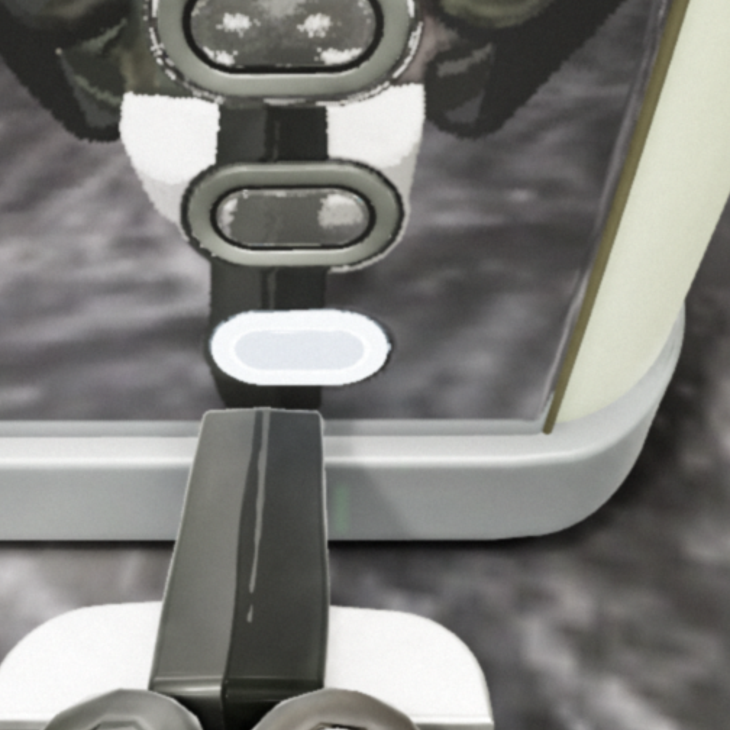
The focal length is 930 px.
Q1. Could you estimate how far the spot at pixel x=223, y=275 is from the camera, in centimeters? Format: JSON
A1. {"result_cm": 8}

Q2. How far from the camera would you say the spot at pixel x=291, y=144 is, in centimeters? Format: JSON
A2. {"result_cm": 7}

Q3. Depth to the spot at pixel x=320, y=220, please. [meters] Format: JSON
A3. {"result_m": 0.08}

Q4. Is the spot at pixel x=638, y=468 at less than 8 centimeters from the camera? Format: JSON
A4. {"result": false}

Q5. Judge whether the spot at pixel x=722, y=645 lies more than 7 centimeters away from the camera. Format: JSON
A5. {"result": true}

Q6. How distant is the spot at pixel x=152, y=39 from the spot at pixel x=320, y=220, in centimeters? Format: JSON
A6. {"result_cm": 2}

